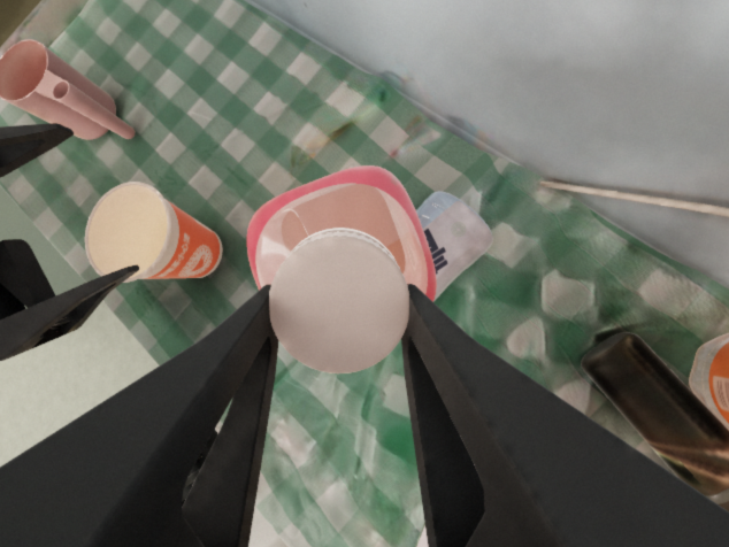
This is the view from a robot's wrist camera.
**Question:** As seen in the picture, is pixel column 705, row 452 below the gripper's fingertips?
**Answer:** yes

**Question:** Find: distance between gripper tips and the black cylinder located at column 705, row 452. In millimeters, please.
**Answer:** 341 millimeters

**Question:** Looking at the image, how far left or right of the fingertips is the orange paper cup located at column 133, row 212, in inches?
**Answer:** 8.4 inches left

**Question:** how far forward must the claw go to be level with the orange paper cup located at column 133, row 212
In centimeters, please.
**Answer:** 24.7 centimeters

